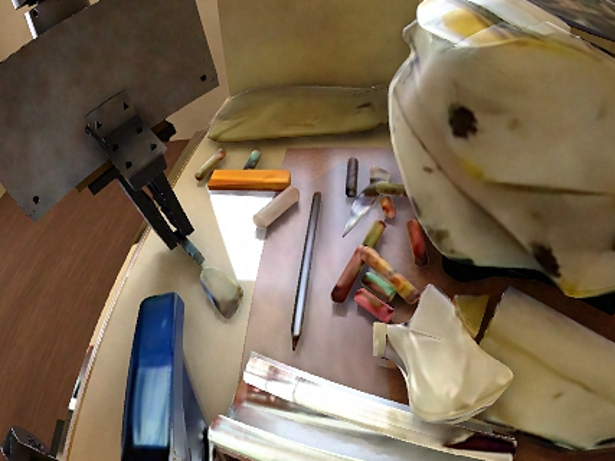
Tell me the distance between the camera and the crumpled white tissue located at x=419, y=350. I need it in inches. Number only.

6.2

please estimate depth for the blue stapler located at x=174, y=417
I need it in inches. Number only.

5.2

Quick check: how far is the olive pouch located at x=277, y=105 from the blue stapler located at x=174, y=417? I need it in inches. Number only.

14.7

